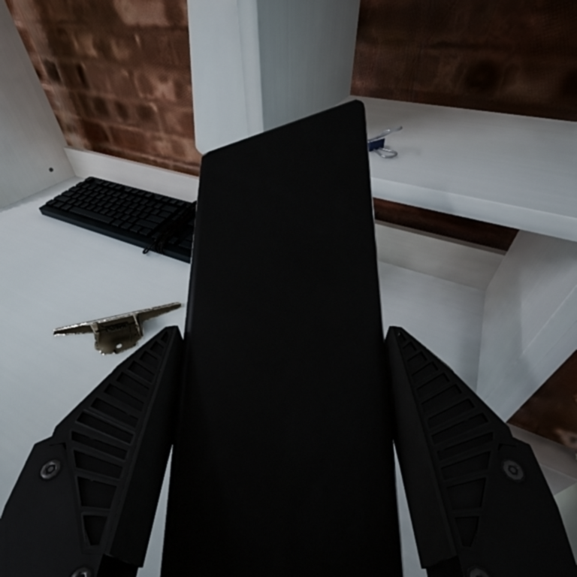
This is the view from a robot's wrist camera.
Prompt: Need the closer of the black case seen at 297,504 and pixel 450,523 to the camera.
Response: pixel 450,523

Prompt: Identify whichever of the black keyboard seen at 104,203 and the blue binder clip seen at 375,146 lies farther from the camera.
Response: black keyboard

Prompt: Camera-to-pixel 339,385 range? [metres] Digits only.
Response: 0.113

Prompt: Find the distance between the black keyboard seen at 104,203 and pixel 31,484. [metres] Digits only.
Response: 0.720

Prompt: From the black case seen at 297,504, how far is the blue binder clip seen at 375,146? [metres] Digits only.
Response: 0.281

